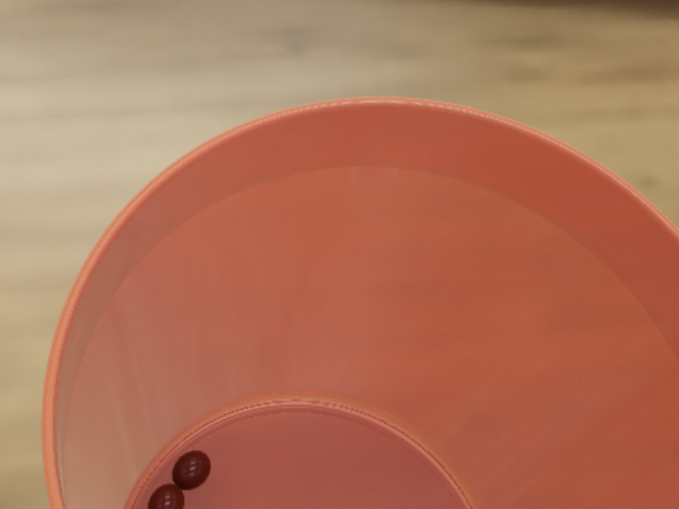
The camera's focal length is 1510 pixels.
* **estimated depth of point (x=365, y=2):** 274 mm
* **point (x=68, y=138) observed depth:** 253 mm
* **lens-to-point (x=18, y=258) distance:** 242 mm
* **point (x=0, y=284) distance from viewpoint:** 240 mm
